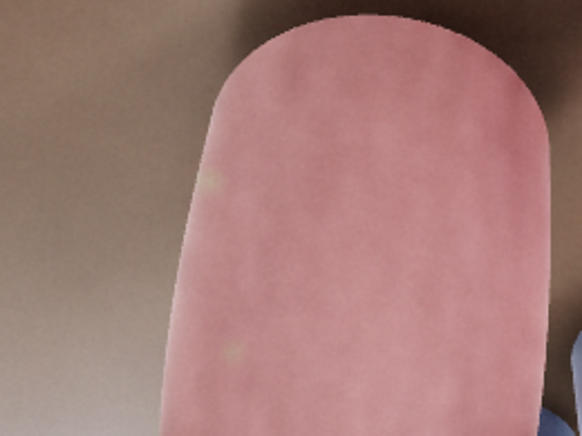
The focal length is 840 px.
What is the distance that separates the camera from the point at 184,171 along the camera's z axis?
233 millimetres

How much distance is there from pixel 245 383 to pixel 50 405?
236 millimetres

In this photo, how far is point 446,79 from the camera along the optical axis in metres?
0.16

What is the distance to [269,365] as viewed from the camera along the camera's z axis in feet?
0.41

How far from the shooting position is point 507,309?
136mm

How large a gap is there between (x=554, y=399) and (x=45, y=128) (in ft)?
0.61

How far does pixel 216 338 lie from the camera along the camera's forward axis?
0.13m

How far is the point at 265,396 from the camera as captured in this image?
12.2 centimetres

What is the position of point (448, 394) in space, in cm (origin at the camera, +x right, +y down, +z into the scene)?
(2.4, 2.6, 12.2)

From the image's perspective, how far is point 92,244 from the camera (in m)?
0.26

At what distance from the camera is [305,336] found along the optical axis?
0.409 feet

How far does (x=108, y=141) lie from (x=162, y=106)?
0.84 inches

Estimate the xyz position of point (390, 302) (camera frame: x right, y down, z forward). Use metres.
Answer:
(0.015, 0.013, 0.127)

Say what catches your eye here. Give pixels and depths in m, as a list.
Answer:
- pink cup (395, 276): 0.129 m

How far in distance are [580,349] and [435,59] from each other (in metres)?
0.13
